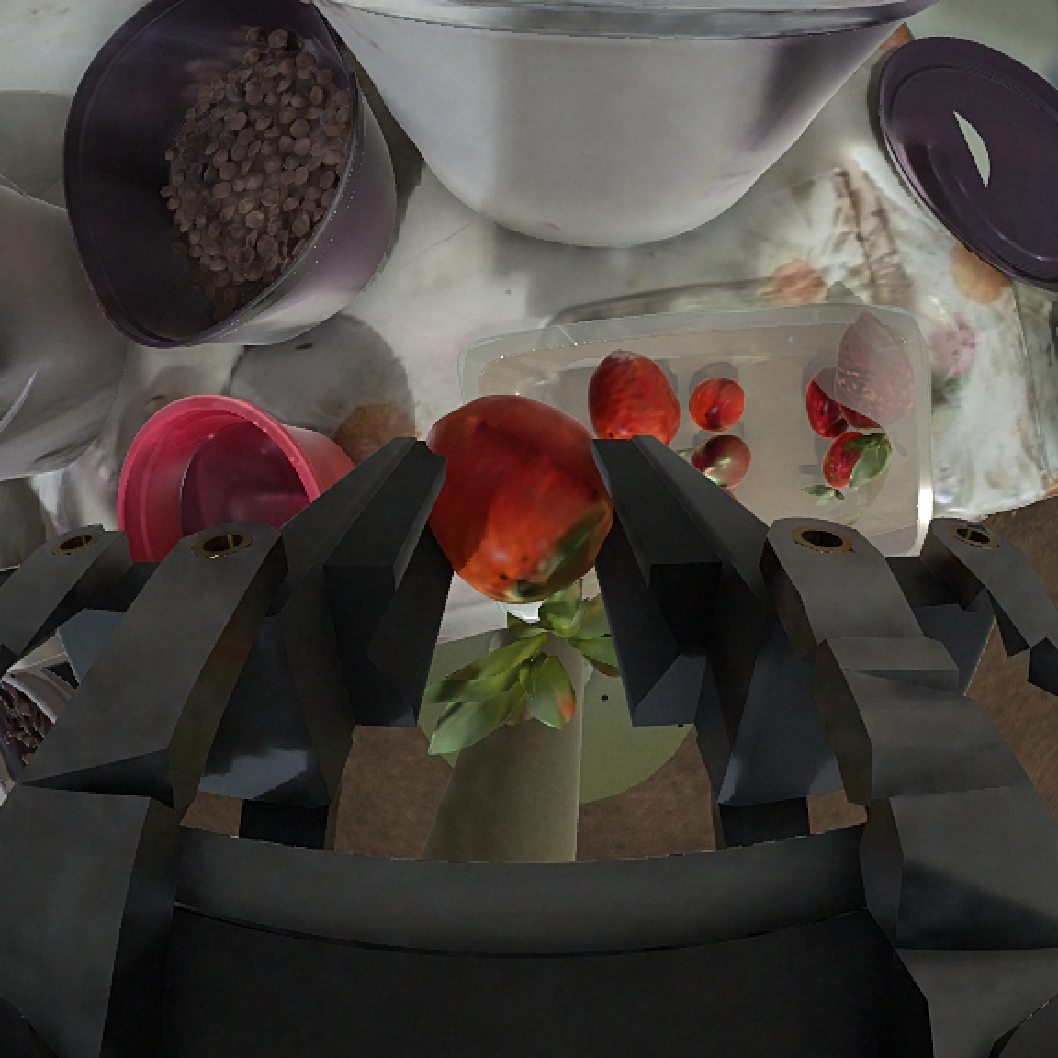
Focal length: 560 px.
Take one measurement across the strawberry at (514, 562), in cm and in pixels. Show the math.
Actual size ≈ 6.1 cm
Edge pixels: (507, 394), (522, 721)
Size in the image = √((522 − 507)² + (721 − 394)²) = 327 px
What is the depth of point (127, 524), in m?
0.185
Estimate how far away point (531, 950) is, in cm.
2.0
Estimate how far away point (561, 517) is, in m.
0.093
